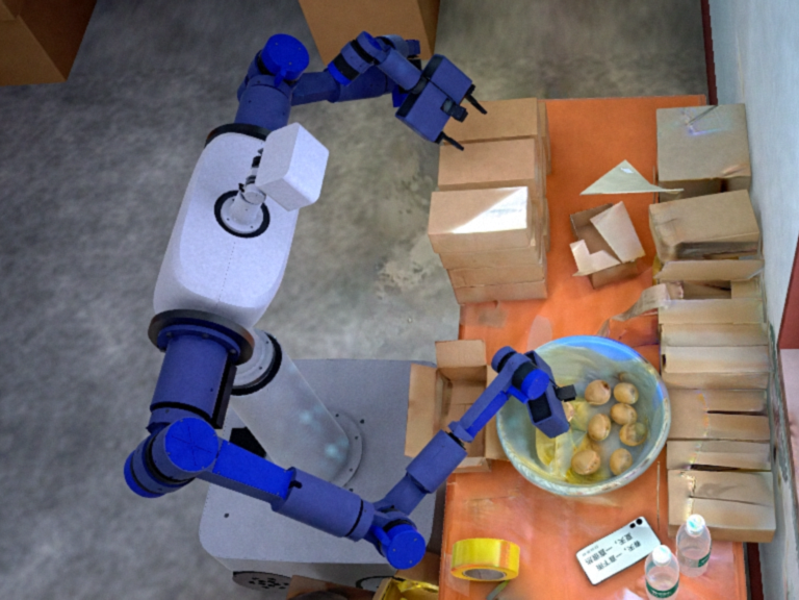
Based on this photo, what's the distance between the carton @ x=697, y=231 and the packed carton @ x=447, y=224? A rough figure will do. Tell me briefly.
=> 0.5 meters
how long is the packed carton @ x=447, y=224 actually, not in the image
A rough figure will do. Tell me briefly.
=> Estimated 0.2 meters.
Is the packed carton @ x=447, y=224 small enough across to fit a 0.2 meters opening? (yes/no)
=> Yes.
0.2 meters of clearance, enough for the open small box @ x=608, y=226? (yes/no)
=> Yes.
